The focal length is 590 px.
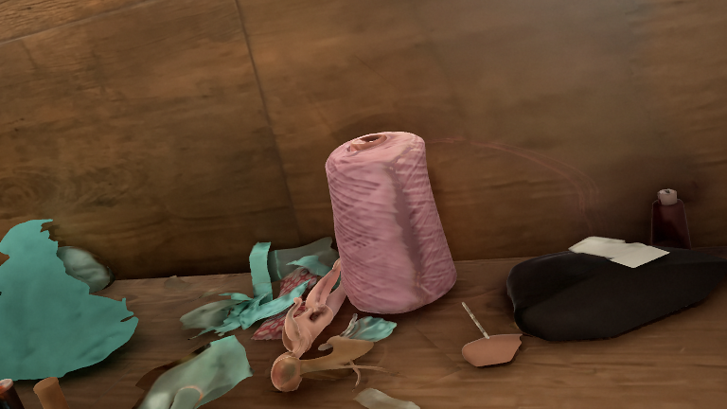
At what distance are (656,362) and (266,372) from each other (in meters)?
0.354

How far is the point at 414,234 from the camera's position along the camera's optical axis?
0.602m

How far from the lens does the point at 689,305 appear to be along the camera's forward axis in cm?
53.6

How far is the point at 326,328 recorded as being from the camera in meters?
0.645

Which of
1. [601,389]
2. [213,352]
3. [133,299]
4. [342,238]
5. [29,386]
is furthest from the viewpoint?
[133,299]

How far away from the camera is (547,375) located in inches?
19.20

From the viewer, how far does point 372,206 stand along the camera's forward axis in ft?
1.936

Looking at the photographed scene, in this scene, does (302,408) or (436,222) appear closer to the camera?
(302,408)

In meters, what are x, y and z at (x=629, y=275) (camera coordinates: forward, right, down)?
(0.544, 0.247, 0.065)

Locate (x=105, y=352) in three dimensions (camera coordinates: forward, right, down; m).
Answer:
(0.673, -0.296, 0.170)

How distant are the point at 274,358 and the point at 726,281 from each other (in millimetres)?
449

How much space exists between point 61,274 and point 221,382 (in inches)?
17.80

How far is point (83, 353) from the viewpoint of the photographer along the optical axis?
0.682 m

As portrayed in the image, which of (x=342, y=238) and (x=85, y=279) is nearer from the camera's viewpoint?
(x=342, y=238)

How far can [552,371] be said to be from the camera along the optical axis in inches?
19.33

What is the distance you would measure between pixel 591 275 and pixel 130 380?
1.604ft

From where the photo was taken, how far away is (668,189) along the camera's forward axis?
614 millimetres
